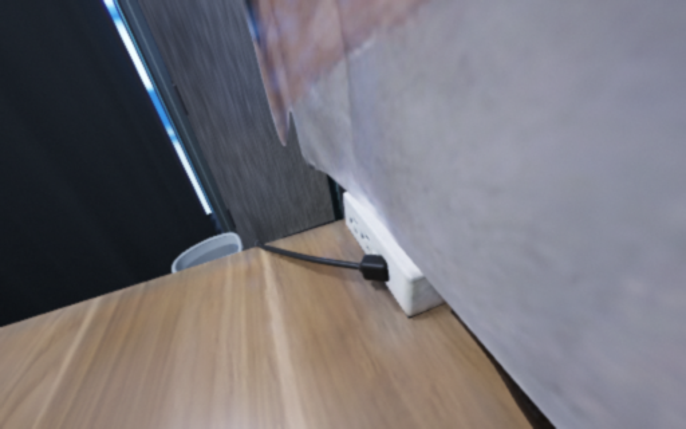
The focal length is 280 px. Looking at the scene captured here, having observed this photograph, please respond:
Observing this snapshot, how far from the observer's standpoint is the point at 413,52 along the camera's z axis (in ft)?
0.45

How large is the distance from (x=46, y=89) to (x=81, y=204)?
17.70 inches

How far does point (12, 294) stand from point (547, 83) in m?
2.04

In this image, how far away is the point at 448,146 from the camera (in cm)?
13.2

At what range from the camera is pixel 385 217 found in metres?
0.23

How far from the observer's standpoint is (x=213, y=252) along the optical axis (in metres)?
1.32

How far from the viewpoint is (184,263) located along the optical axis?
4.027 feet

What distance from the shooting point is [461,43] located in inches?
4.29

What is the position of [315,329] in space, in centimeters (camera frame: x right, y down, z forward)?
(-2.2, 9.3, 22.6)

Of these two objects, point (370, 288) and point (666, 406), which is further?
point (370, 288)

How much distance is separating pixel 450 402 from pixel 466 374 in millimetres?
22

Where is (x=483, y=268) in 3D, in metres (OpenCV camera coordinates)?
(0.066, 0.025, 0.130)

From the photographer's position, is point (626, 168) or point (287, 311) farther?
point (287, 311)

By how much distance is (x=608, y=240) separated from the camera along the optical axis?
77mm

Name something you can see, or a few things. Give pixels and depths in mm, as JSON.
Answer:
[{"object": "white power outlet box", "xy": [374, 266], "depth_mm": 229}]

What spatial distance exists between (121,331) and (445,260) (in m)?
0.28

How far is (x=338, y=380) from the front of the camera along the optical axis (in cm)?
19.1
